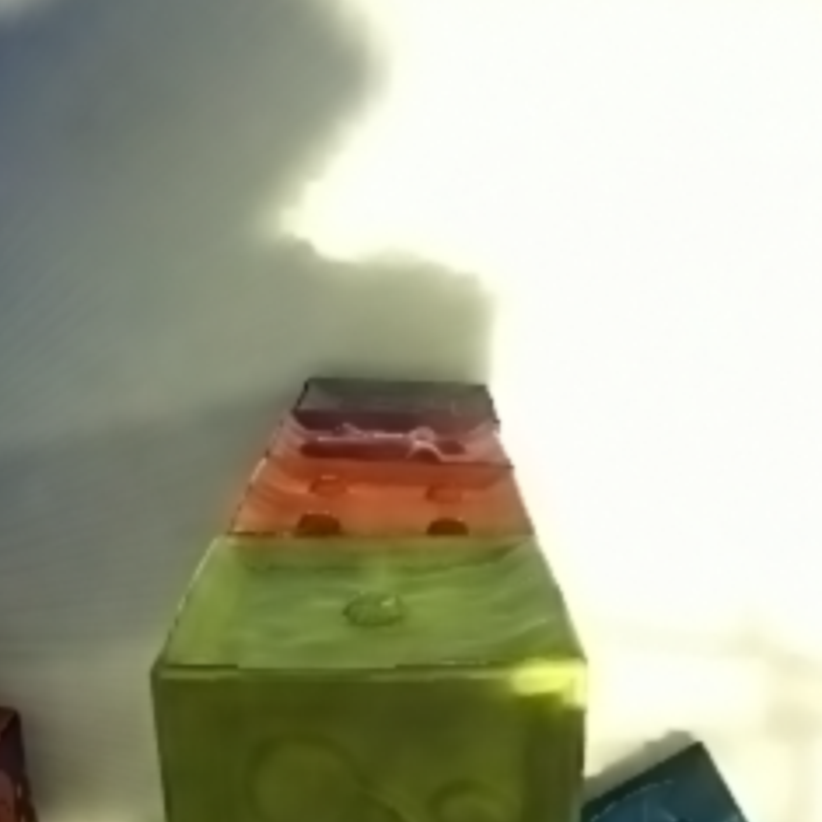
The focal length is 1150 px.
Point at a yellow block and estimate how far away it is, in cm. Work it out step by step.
Location: (313, 736)
Edges: (161, 769), (583, 769)
Size in the image = 583 - 161 = 422 px
Actual size ≈ 5.3 cm
Depth = focal length · actual size / size in the image = 1150 · 5.3 / 422 = 14.4 cm
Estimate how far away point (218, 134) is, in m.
0.335
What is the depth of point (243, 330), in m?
0.343
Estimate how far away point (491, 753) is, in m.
0.138
